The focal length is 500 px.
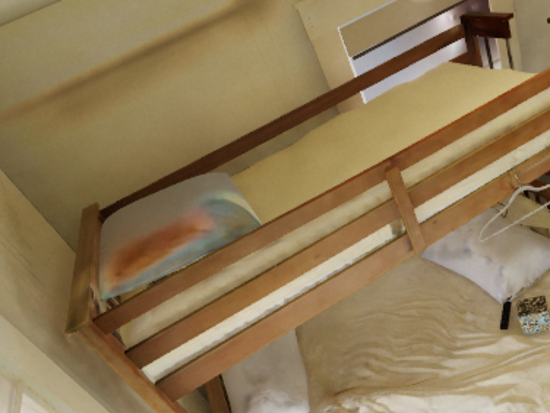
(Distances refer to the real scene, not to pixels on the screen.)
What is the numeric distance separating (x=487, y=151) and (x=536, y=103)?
0.909 ft

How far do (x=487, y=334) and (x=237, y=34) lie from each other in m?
1.79

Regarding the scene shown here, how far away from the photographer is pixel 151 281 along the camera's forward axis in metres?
1.81

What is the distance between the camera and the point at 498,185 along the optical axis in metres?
1.85

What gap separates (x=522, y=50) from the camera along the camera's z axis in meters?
2.94

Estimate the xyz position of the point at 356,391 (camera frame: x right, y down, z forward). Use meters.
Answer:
(0.357, 0.839, 2.152)

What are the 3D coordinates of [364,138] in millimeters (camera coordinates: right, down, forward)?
(398, -291, 2225)

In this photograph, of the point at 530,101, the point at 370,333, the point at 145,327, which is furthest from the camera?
the point at 370,333

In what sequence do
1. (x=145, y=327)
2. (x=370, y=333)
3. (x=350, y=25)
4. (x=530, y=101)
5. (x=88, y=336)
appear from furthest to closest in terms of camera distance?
(x=350, y=25), (x=370, y=333), (x=530, y=101), (x=145, y=327), (x=88, y=336)

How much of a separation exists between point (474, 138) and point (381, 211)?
0.45 m

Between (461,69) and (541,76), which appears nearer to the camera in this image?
(541,76)

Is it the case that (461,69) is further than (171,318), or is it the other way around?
(461,69)

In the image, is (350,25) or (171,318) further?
(350,25)

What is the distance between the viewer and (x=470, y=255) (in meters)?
2.44

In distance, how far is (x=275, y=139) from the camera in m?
2.72

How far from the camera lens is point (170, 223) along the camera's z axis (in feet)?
6.32

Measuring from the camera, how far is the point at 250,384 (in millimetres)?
2343

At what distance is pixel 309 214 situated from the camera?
1.67 m

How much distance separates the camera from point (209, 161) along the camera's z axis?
2.62 meters

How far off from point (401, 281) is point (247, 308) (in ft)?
4.00

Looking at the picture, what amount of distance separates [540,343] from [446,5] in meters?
1.84

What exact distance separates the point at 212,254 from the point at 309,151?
3.104 feet

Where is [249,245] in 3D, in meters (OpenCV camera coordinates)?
(-0.075, 0.130, 1.651)
